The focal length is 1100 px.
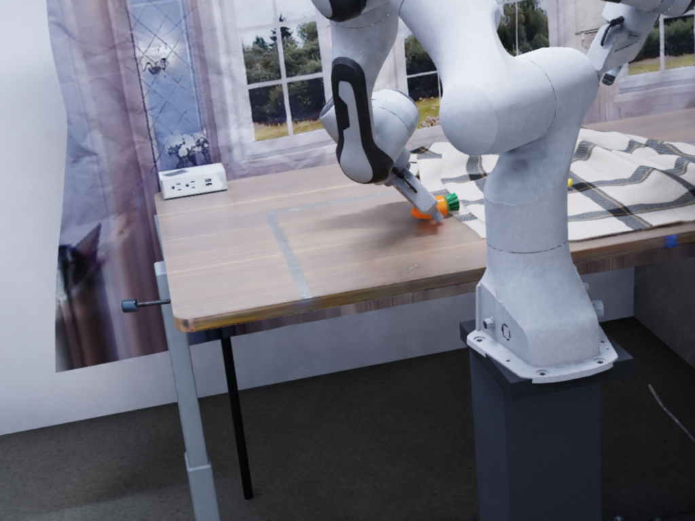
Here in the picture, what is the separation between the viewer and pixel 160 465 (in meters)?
3.022

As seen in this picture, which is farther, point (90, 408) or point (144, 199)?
point (90, 408)

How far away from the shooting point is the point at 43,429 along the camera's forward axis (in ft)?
10.769

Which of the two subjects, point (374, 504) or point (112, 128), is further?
point (374, 504)

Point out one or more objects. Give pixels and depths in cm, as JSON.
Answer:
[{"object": "white power socket box", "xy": [199, 184], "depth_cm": 236.3}]

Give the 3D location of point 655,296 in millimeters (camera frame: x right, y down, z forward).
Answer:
(958, 113, 3431)

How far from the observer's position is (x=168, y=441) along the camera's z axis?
3.142 meters

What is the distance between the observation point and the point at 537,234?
1440 mm

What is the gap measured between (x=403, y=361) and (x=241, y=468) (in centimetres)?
84.0

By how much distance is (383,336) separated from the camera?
3.439 meters

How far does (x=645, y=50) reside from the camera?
2.591 m

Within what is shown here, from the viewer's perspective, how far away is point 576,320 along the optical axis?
1.421m

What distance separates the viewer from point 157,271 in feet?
6.922

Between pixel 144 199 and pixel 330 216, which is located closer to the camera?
pixel 330 216

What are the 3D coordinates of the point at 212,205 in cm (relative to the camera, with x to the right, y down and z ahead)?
(-28.1, -11.5, 229.7)

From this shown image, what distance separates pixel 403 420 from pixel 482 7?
6.168 ft

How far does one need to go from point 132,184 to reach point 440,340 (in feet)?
4.573

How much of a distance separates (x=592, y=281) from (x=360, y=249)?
174.1 cm
